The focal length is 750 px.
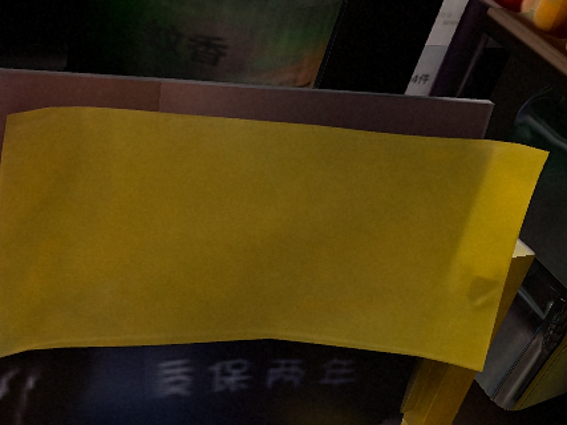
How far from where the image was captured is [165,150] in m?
0.262

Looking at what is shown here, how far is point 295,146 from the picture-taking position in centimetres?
27.7

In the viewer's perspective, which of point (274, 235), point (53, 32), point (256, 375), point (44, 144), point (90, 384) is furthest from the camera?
point (53, 32)

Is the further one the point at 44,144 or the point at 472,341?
the point at 472,341

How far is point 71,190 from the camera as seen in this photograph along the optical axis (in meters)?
0.258

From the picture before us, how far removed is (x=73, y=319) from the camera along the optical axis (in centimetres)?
29.1

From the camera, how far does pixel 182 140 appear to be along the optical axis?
0.261 m

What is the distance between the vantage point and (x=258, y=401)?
1.175 feet

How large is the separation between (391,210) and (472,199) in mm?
35

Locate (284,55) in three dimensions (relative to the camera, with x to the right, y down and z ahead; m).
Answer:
(0.001, -0.070, 0.333)

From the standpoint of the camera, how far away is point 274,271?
306 mm

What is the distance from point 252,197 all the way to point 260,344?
0.090 meters

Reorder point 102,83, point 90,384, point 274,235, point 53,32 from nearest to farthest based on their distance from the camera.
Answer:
point 102,83 < point 274,235 < point 90,384 < point 53,32

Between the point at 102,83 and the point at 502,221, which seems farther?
the point at 502,221

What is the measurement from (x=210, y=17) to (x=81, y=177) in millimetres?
94

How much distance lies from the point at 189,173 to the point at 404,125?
92mm

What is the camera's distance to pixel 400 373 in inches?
14.51

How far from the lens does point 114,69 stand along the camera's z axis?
0.333 m

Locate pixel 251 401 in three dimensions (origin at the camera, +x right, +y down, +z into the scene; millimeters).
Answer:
(-15, 90, 357)

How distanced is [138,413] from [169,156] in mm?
141

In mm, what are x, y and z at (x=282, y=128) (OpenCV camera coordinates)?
(0, -30, 270)

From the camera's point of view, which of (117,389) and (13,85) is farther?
(117,389)

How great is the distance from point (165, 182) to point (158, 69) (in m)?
0.076
